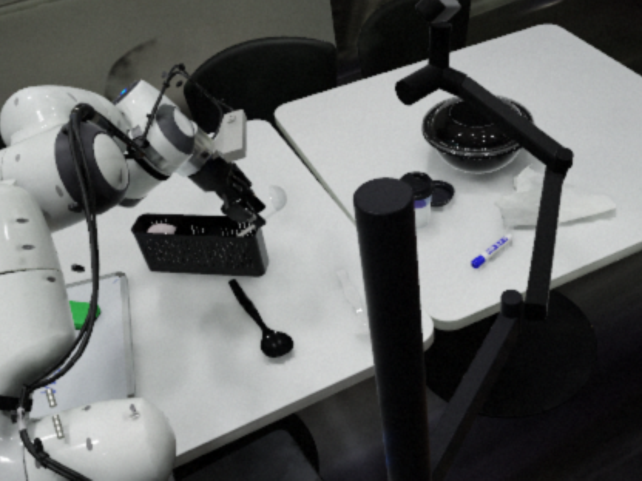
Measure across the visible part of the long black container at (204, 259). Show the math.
Physical size ≈ 26.3 cm
Opposite edges: (135, 241), (266, 247)
Apparent size = √((266 − 135)² + (247 − 241)²) = 131 px
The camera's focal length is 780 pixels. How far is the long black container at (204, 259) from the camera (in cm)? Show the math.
Distance from the camera = focal length × physical size ÷ apparent size = 780 × 26.3 ÷ 131 = 156.6 cm
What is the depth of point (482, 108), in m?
1.045
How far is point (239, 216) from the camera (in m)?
1.435
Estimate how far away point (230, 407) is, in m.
1.337
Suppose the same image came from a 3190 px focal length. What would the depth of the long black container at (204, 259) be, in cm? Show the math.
Distance from the camera = focal length × physical size ÷ apparent size = 3190 × 26.3 ÷ 131 = 640.4 cm
